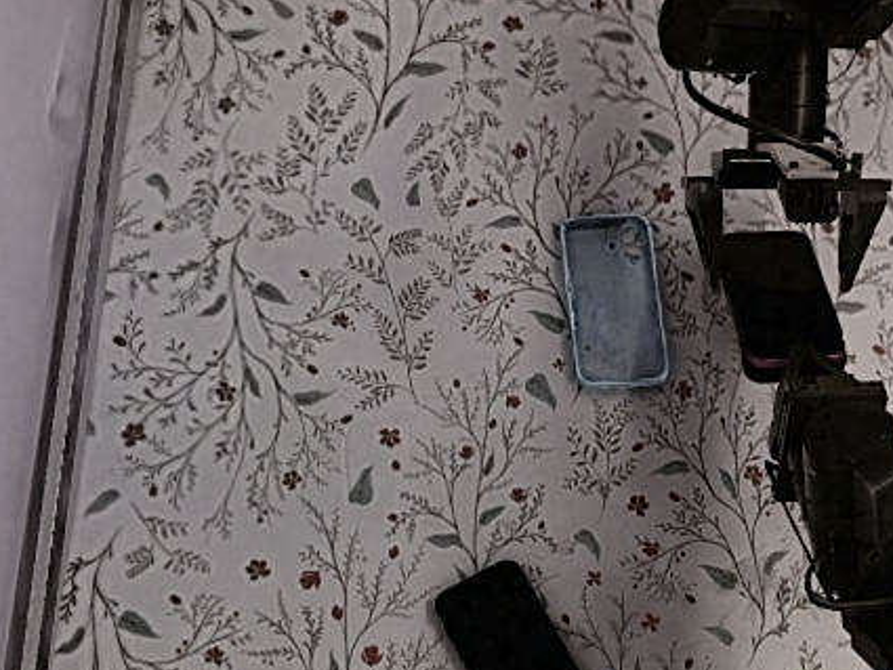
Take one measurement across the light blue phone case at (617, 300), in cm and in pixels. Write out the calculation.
Physical span ≈ 7.8 cm
Endpoints: (567, 306), (659, 295)
Span in the image = √((659 − 567)² + (306 − 295)²) = 93 px
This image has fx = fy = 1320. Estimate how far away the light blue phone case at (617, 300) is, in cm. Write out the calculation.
Depth = focal length × physical span / span in the image = 1320 × 7.8 / 93 = 110.7 cm
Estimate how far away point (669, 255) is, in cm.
110.1
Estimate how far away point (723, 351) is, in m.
1.078
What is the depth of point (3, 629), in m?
0.966
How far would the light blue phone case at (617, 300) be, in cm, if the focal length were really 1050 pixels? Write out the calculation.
Depth = focal length × physical span / span in the image = 1050 × 7.8 / 93 = 88.1 cm
